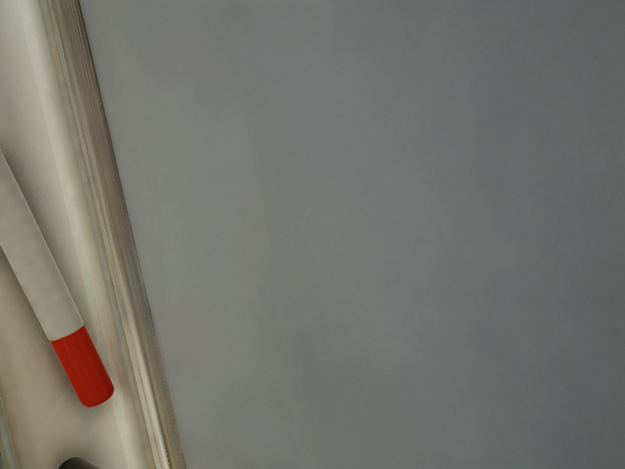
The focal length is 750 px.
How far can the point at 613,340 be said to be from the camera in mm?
97

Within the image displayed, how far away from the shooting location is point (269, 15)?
14.1 centimetres

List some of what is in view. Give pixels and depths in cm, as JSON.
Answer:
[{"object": "white marker", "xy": [23, 235], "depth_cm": 20.8}, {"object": "red cap", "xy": [88, 375], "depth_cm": 21.7}]

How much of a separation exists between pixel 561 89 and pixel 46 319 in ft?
0.541

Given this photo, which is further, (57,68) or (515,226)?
(57,68)

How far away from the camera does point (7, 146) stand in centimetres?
21.8

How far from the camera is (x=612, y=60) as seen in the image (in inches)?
3.50

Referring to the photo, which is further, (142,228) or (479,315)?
(142,228)

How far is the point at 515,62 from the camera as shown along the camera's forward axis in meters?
0.100

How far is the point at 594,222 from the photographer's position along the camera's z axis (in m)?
0.096

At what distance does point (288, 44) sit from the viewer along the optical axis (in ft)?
0.453

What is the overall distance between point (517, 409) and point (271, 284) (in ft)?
0.211

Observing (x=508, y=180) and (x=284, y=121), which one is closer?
(x=508, y=180)

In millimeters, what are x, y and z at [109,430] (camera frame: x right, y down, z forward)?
(-63, 61, 232)

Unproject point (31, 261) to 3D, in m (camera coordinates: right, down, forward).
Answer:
(-0.078, 0.008, 0.209)

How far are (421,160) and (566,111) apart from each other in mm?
27

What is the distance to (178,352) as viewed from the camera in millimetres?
208

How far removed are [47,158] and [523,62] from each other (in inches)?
6.53
